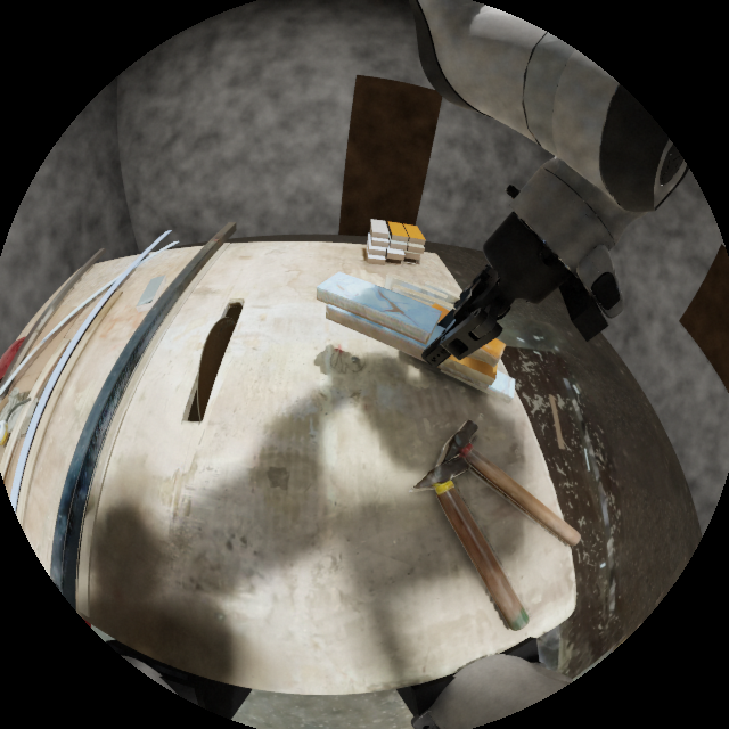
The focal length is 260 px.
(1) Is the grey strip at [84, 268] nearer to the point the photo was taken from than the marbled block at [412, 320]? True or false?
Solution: False
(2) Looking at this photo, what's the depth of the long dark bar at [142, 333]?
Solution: 396 millimetres
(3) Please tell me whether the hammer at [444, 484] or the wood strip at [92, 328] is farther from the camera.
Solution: The wood strip
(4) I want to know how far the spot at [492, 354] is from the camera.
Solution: 370 millimetres
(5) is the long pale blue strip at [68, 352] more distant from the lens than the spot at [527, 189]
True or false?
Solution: True
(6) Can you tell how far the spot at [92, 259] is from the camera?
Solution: 646 millimetres
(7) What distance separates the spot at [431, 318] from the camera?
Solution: 286 millimetres
